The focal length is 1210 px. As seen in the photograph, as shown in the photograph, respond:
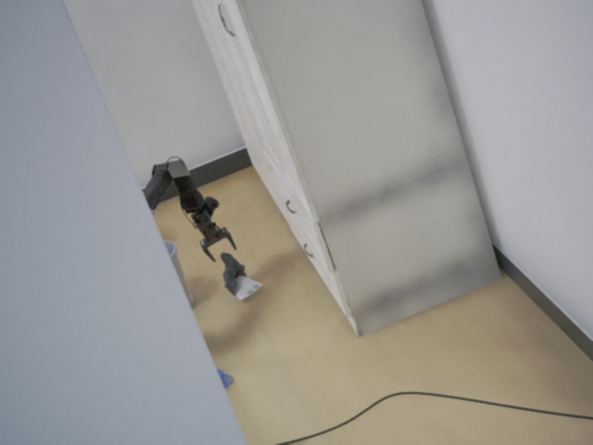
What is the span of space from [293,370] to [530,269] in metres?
0.837

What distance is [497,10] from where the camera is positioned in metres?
3.116

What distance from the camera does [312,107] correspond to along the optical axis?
368.6 cm

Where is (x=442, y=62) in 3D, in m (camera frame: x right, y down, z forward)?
(0.463, -0.507, 3.831)

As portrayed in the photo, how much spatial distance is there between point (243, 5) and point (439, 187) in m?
0.886

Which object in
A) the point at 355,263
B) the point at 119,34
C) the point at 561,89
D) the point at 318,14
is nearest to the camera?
the point at 561,89

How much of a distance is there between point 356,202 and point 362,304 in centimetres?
36.2

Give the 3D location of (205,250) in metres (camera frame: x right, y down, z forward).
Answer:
(-0.337, 0.104, 4.463)

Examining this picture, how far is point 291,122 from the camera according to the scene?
3.689 m

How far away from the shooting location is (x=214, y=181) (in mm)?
5621

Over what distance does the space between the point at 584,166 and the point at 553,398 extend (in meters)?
0.782

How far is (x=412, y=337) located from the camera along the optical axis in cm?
391.0

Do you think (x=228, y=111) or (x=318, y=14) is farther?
(x=228, y=111)

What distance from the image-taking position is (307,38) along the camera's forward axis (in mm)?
3604

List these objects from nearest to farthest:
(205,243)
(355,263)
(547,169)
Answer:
1. (547,169)
2. (355,263)
3. (205,243)

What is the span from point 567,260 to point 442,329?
63.9cm

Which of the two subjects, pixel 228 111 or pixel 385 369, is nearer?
pixel 385 369

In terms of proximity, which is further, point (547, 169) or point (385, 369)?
point (385, 369)

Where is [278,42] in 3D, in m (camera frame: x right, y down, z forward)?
(-0.054, -0.536, 3.588)

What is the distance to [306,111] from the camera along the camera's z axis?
3687mm

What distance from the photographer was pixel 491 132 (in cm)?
360.5

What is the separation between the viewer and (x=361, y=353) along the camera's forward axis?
3923mm

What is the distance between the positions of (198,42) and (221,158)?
0.558 m
